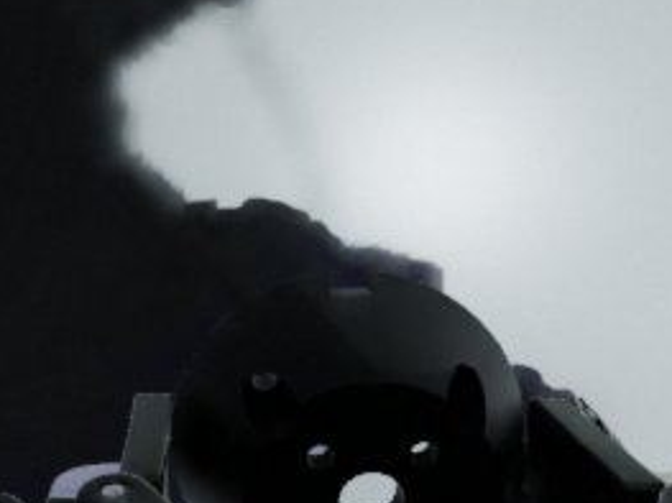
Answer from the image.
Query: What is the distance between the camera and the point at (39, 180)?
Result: About 19.7 cm.
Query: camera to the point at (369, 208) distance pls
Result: About 21.6 cm.
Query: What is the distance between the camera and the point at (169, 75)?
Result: About 19.8 cm.
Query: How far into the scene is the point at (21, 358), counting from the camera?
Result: About 20.7 cm.
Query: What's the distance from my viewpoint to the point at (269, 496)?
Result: About 13.8 cm.
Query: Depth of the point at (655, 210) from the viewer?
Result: About 23.0 cm.
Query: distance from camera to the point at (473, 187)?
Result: About 22.0 cm.
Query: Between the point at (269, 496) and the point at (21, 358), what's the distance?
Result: About 10.6 cm.
